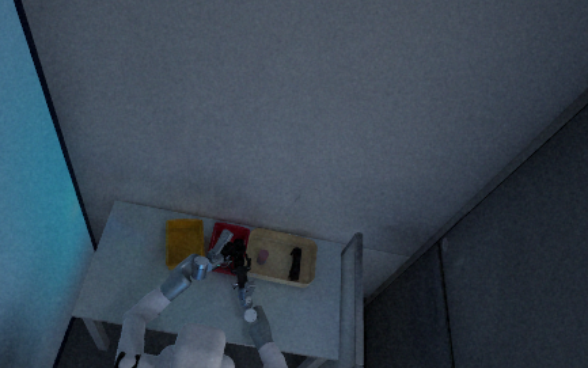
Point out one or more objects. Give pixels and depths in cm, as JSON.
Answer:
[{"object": "black garbage bag roll", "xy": [298, 254], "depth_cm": 228.1}]

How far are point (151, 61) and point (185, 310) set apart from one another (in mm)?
1136

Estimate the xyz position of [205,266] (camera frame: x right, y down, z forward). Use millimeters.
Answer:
(-351, 329, 1770)

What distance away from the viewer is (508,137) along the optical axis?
166.0 centimetres

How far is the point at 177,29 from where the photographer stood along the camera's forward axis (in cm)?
138.2

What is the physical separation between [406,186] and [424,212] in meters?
0.228

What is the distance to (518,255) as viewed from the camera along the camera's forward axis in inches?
63.67

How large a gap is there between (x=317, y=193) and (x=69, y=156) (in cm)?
113.4

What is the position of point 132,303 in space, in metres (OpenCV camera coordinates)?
(-0.732, 0.541, 2.008)

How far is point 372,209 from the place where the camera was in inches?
83.86

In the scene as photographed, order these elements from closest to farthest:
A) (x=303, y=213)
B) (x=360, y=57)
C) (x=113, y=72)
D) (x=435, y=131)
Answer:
(x=360, y=57)
(x=113, y=72)
(x=435, y=131)
(x=303, y=213)

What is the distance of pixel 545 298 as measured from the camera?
145.1 centimetres

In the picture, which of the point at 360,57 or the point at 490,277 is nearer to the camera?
the point at 360,57

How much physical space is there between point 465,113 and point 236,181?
0.993 meters

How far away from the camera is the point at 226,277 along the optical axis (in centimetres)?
217.6

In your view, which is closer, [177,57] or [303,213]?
[177,57]

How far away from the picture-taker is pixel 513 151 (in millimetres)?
1717

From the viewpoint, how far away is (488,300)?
173.4 cm
